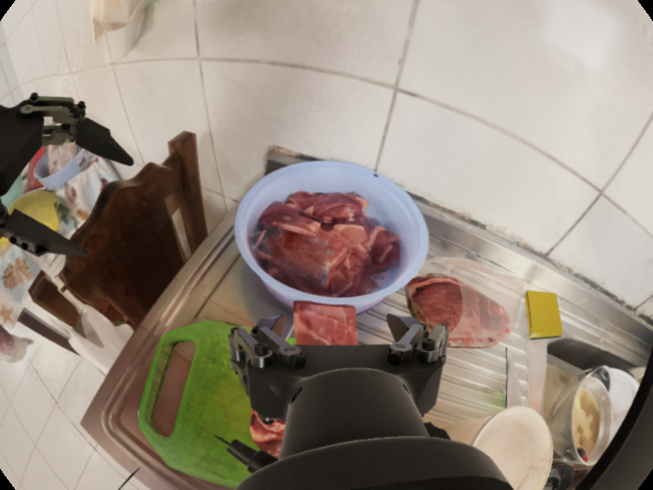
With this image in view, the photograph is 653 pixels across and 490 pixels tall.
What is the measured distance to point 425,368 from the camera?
10.8cm

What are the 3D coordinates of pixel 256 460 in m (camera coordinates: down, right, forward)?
(0.063, -0.020, 0.060)

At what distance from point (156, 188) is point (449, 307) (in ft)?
1.532

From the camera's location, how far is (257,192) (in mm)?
371

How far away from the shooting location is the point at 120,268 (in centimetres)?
35.4

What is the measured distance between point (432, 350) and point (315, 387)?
2.38 inches

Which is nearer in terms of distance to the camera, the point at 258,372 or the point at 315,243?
the point at 258,372

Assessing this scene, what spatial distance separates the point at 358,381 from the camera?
79 mm

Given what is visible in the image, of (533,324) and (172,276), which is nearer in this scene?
(533,324)

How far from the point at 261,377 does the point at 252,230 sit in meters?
0.281

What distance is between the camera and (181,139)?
38.4 centimetres

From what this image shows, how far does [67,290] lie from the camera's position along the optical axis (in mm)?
240

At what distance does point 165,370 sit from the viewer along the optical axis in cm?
26.5

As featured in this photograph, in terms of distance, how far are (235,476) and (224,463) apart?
1.9 centimetres

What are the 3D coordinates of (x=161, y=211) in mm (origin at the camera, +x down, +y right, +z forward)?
(-58, -287, 411)

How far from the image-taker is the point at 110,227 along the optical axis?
29.6 centimetres

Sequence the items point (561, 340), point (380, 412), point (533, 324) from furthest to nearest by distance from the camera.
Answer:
point (561, 340) → point (533, 324) → point (380, 412)
